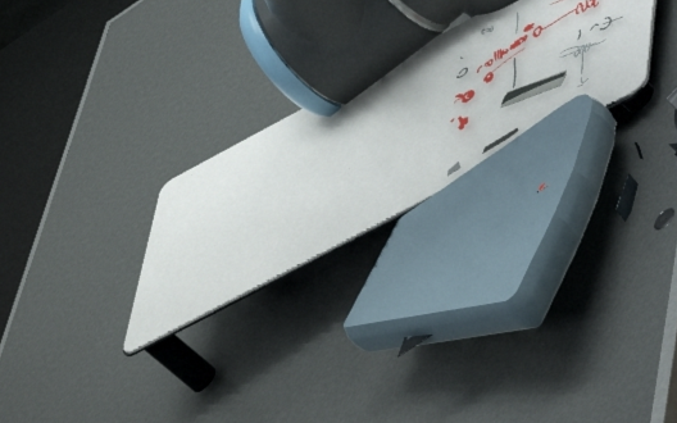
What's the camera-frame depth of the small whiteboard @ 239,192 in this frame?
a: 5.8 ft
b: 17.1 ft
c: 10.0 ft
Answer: c
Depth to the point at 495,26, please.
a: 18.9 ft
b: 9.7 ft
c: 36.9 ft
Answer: b
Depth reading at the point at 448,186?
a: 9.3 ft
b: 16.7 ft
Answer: a
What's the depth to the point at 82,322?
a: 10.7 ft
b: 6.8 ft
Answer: a
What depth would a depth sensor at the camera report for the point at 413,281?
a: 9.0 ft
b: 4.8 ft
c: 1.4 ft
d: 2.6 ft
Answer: a
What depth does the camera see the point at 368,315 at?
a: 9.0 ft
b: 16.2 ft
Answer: a
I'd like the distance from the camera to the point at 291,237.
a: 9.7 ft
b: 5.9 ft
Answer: a
